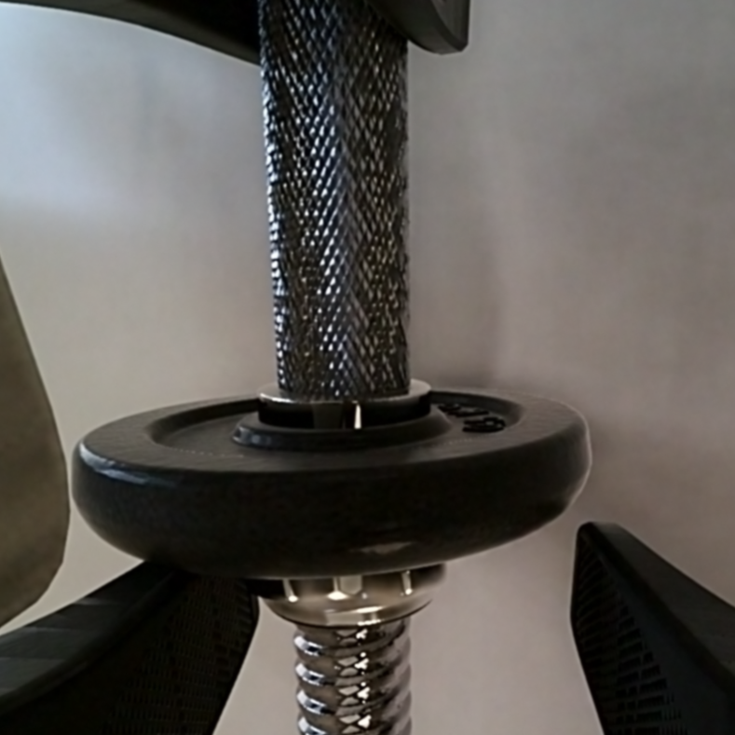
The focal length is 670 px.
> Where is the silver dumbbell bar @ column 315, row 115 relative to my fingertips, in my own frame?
left: 1.5 cm, up: 7.7 cm, forward: 1.4 cm
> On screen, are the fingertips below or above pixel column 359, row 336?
below
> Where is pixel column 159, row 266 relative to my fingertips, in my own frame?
left: 7.9 cm, up: 4.3 cm, forward: 9.9 cm
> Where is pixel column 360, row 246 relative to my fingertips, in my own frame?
left: 0.8 cm, up: 5.6 cm, forward: 1.2 cm
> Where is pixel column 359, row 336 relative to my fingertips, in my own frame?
left: 0.9 cm, up: 4.2 cm, forward: 1.0 cm
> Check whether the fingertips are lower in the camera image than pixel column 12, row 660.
no
